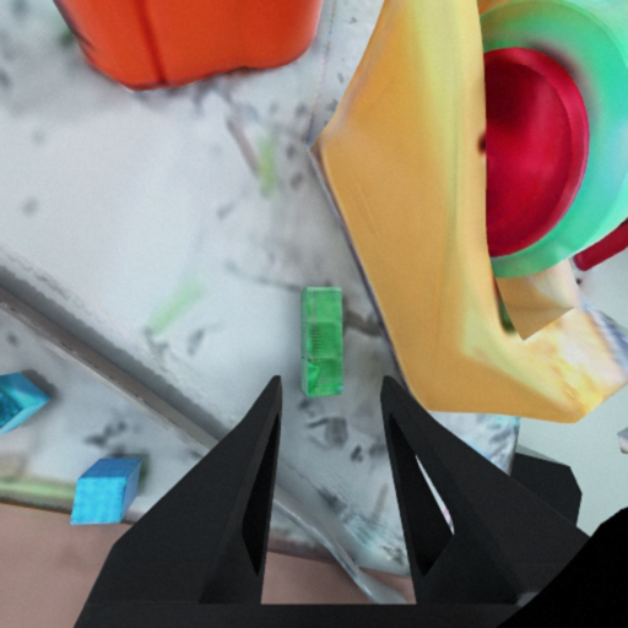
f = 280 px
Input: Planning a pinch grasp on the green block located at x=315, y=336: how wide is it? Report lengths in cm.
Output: I'd estimate 2.4 centimeters.
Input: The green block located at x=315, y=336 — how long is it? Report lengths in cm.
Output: 6.0 centimeters.
